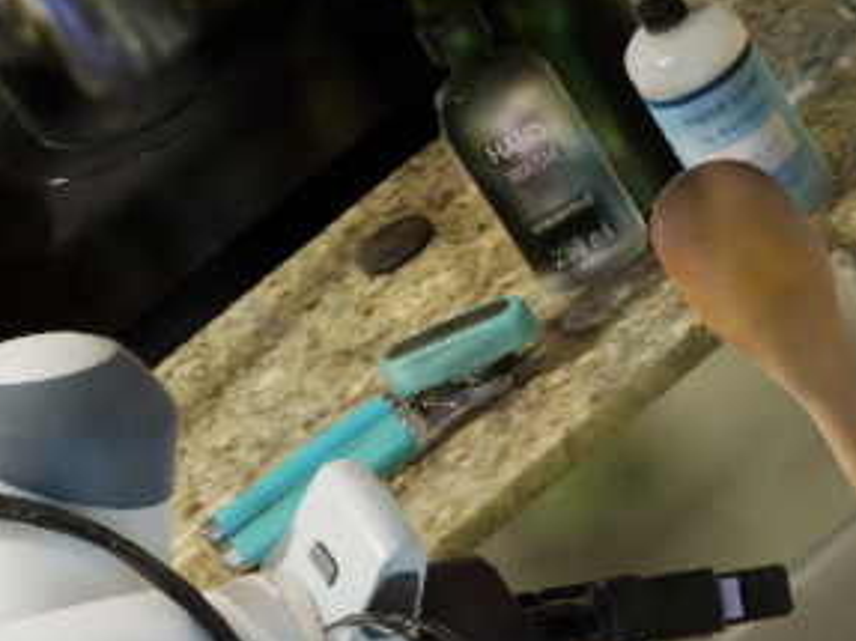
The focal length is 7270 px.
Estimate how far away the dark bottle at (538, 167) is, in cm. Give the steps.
True size ≈ 6.7 cm
Endpoints: (486, 200), (592, 134)
Apparent size = √((592 - 486)² + (200 - 134)²) = 125 px
Depth = focal length · true size / apparent size = 7270 · 6.7 / 125 = 389.7 cm
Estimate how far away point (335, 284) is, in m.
4.05
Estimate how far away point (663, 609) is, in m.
2.94
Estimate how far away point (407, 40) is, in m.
4.22
